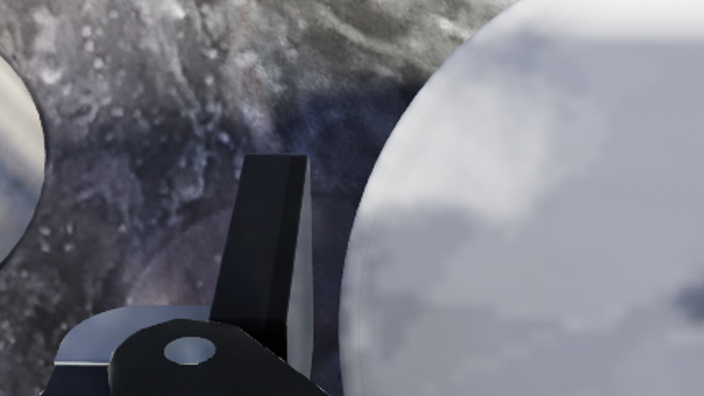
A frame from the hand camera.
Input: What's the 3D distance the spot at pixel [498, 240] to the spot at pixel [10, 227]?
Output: About 356 millimetres
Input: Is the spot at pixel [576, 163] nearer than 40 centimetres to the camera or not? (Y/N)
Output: Y
